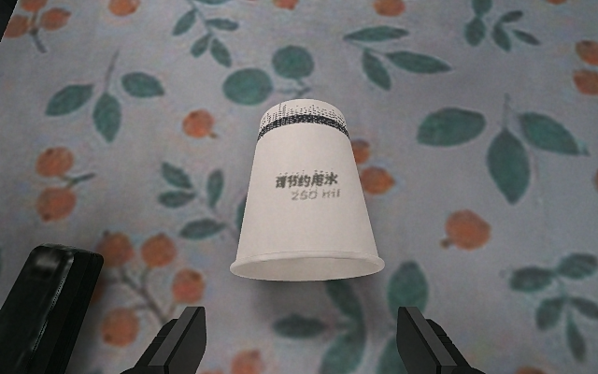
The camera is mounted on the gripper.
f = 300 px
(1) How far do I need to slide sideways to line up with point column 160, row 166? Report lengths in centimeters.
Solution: Left by 9.6 cm.
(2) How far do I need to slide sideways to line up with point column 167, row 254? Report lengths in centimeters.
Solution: Left by 8.4 cm.
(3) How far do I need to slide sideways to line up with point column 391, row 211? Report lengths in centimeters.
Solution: Right by 6.0 cm.
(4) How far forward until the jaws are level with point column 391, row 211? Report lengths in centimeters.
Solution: About 6.3 cm.
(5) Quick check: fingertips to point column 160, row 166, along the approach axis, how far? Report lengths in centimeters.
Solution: About 7.7 cm.
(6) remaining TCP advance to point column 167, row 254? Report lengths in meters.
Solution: About 0.052 m.
